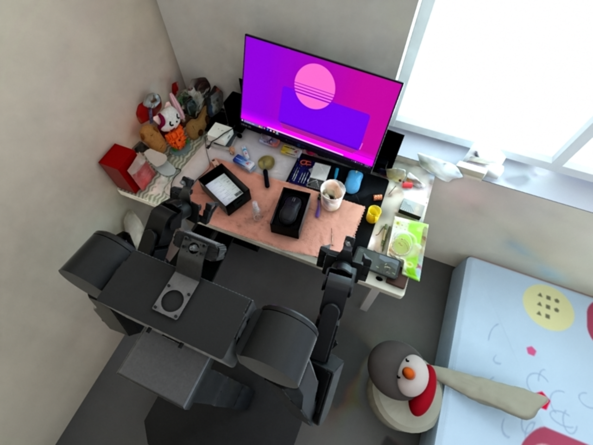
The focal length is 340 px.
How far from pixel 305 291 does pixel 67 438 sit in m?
1.325

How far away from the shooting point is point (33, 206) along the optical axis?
108.2 cm

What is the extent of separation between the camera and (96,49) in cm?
110.8

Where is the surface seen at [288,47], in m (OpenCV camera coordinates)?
(-0.027, -0.583, 1.133)

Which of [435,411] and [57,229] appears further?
[435,411]

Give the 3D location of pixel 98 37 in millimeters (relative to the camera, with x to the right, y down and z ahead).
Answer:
(-639, -598, 1101)

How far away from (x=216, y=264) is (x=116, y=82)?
90.1 centimetres

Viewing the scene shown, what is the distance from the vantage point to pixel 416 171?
1436 millimetres

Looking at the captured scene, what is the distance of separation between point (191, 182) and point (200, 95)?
2.329ft

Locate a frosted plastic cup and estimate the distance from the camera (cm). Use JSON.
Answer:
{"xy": [335, 193], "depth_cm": 131.8}

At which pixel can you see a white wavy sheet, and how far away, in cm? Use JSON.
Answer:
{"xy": [425, 161], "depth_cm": 138.0}

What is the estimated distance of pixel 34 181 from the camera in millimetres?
1058

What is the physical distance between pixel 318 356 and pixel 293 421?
0.754 metres

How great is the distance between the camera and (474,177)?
137.0 centimetres

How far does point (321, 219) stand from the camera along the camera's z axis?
4.331 feet

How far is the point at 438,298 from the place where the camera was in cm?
191.2

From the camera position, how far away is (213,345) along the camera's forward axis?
1.883ft

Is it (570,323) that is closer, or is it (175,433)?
(175,433)

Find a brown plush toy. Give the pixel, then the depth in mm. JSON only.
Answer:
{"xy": [147, 131], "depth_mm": 1360}

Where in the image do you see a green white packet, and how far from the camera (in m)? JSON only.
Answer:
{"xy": [406, 228], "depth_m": 1.270}
